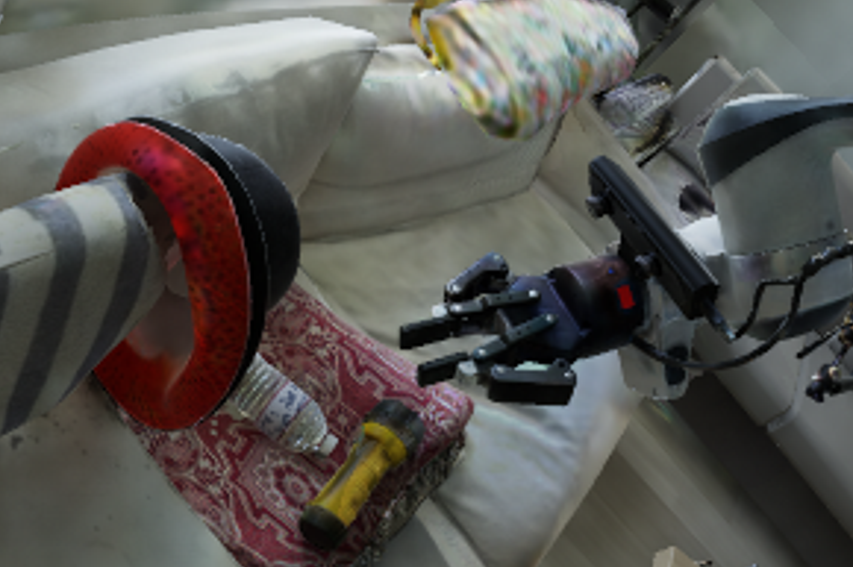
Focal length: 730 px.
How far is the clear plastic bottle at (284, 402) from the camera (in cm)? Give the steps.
Physical size ≈ 6.7 cm
Endpoints: (261, 430), (298, 387)
Apparent size = √((298 − 261)² + (430 − 387)²) = 57 px
Distance from the camera = focal length × physical size / apparent size = 730 × 6.7 / 57 = 85.8 cm
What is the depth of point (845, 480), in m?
1.886
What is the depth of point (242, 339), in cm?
43.6
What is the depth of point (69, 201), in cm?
34.2
